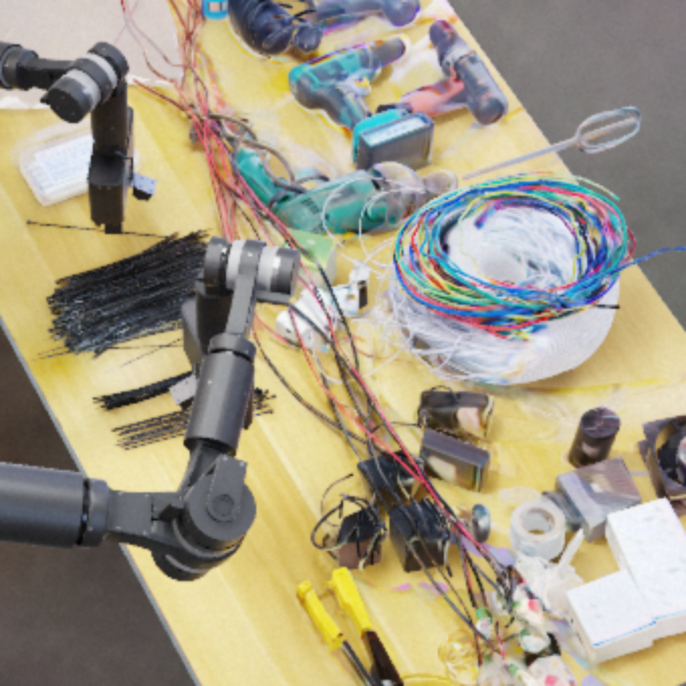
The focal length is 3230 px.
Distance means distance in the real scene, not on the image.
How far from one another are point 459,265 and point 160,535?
89.0cm

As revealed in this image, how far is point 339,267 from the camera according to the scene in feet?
14.05

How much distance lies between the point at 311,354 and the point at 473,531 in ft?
1.15

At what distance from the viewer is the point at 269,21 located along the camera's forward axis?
14.729 feet

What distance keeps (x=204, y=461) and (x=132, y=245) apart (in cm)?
84.2

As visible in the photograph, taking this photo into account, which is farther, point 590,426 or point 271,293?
point 590,426

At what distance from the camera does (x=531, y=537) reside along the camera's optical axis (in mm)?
3942

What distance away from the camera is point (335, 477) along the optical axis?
4.05m

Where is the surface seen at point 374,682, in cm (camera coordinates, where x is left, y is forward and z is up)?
(-3.7, 382.7, -40.2)

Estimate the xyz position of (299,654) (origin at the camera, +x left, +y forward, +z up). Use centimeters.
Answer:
(5.2, 387.7, -37.4)

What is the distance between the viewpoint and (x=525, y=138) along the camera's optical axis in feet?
14.57

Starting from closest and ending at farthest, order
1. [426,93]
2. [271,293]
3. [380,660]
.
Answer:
[271,293]
[380,660]
[426,93]

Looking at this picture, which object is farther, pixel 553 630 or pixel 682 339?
pixel 682 339

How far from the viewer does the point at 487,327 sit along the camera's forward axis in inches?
159.43

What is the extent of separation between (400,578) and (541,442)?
0.919 feet

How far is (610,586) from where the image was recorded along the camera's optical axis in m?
3.89

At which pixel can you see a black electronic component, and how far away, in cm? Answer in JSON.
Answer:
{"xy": [420, 511], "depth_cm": 393.3}

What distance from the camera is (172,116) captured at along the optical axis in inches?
175.52
